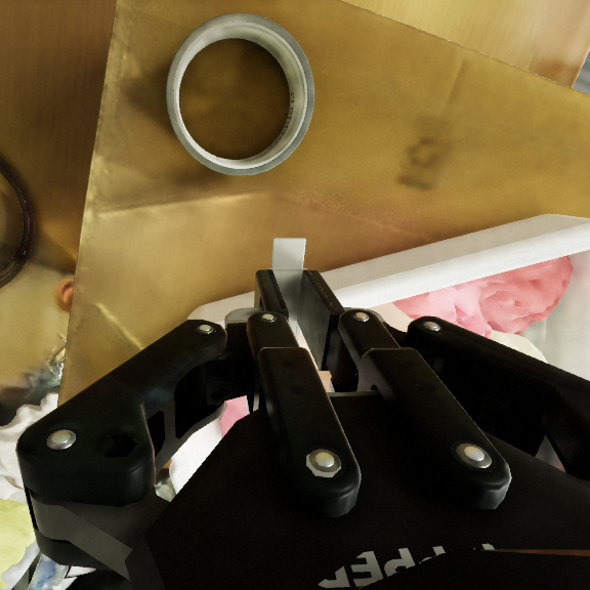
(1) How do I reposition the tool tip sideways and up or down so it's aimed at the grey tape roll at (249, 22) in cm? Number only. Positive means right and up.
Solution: (0, 10)
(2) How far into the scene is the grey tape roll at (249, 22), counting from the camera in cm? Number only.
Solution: 24
